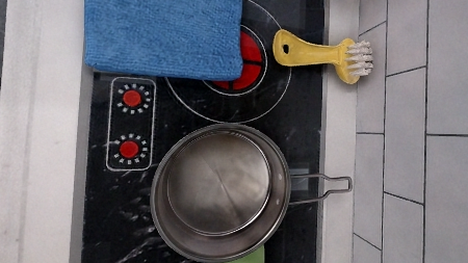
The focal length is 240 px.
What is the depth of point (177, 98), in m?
0.183
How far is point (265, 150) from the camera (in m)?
0.197
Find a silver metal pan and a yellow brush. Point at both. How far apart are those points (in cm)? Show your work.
Silver metal pan: pixel (232, 212), depth ≈ 19.3 cm
Yellow brush: pixel (309, 54), depth ≈ 21.4 cm
Gap in the image plane ≈ 15.0 cm
Depth gap = 21.4 - 19.3 = 2.1 cm
Total distance = √(gap in the image plane² + depth gap²) = √(15.0² + 2.1²) = 15.1 cm
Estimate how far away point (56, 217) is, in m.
0.162
